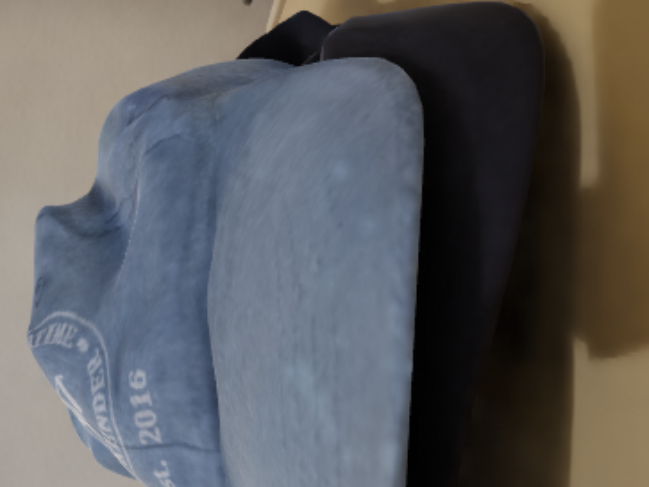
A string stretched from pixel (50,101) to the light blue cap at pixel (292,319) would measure 53 centimeters.
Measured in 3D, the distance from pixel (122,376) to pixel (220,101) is 8 centimeters.
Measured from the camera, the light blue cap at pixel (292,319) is 10 centimeters away.
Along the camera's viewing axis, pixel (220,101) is 18 centimeters out.
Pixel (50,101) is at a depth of 55 centimeters.
